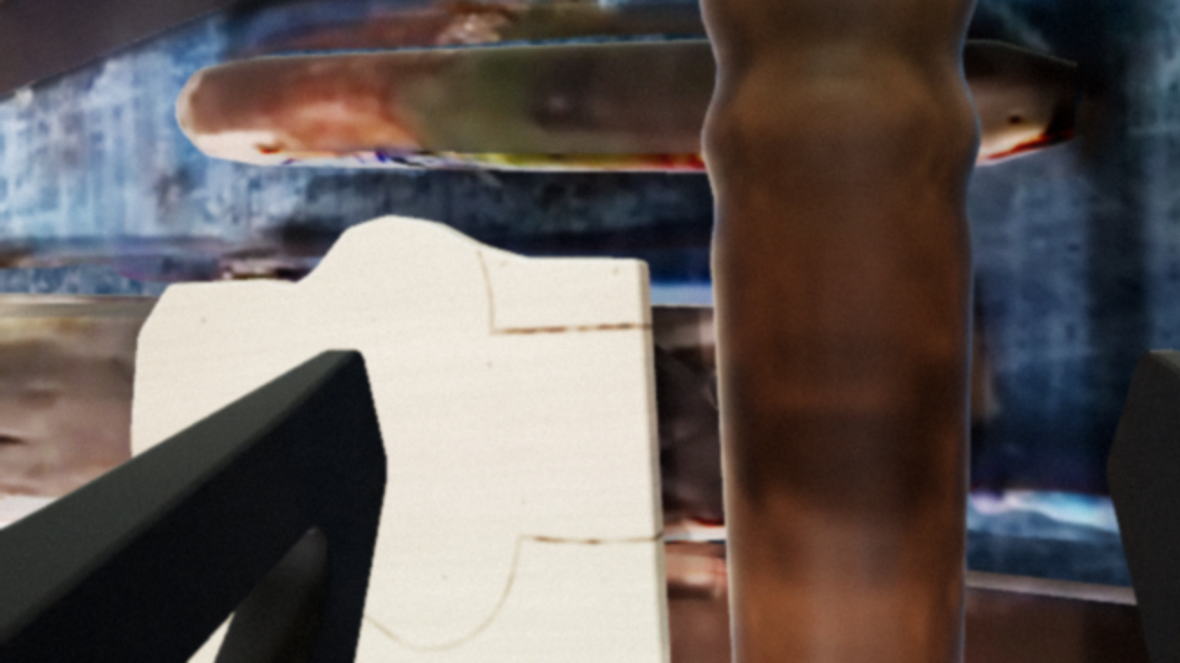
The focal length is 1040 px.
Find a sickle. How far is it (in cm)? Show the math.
Pixel: (855, 636)
Opposite edges: (712, 290), (973, 287)
Size in the image = √((973 − 712)² + (290 − 287)²) = 261 px
Physical size ≈ 3.0 cm
Depth = focal length × physical size / size in the image = 1040 × 3.0 / 261 = 12.0 cm
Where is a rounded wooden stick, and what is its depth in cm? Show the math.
Pixel: (369, 102)
Opposite edges: (446, 49), (446, 169)
Size in the image = 169 − 49 = 120 px
Physical size ≈ 4.0 cm
Depth = focal length × physical size / size in the image = 1040 × 4.0 / 120 = 34.7 cm
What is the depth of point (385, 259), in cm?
32.8
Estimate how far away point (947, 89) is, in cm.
11.7
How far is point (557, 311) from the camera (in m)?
0.312
